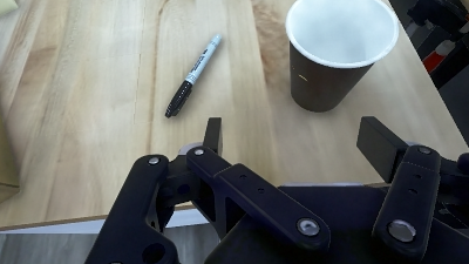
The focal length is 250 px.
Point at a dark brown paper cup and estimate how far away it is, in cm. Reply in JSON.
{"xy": [349, 31], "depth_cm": 24.9}
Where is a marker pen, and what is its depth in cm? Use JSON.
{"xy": [192, 73], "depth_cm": 31.3}
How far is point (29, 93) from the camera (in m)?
0.337
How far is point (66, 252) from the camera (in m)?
1.051
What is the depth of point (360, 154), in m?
0.262
